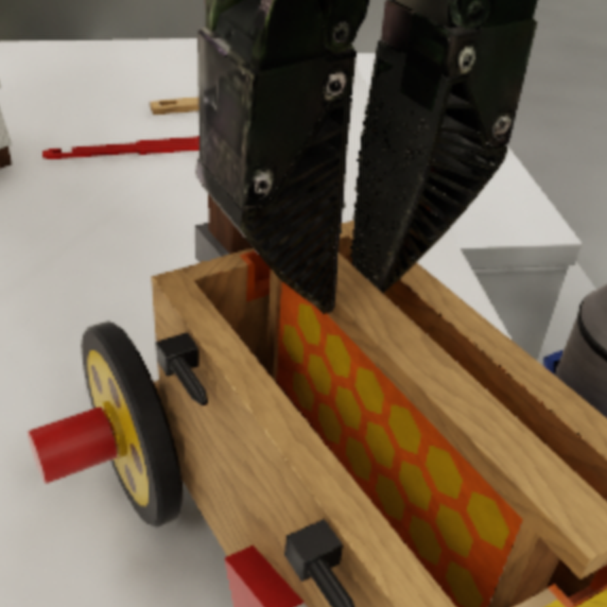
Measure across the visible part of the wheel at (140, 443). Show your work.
True size ~ 7.6 cm
Opposite edges: (98, 322), (167, 522)
Apparent size = sqrt((167 - 98)**2 + (522 - 322)**2) = 212 px
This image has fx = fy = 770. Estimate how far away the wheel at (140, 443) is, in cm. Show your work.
Distance from the camera = focal length * true size / apparent size = 770 * 7.6 / 212 = 27.6 cm
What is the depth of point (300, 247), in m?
0.185
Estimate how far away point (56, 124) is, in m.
0.589
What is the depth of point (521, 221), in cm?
113.7
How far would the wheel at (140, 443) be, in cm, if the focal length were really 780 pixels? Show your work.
Distance from the camera = focal length * true size / apparent size = 780 * 7.6 / 212 = 28.0 cm
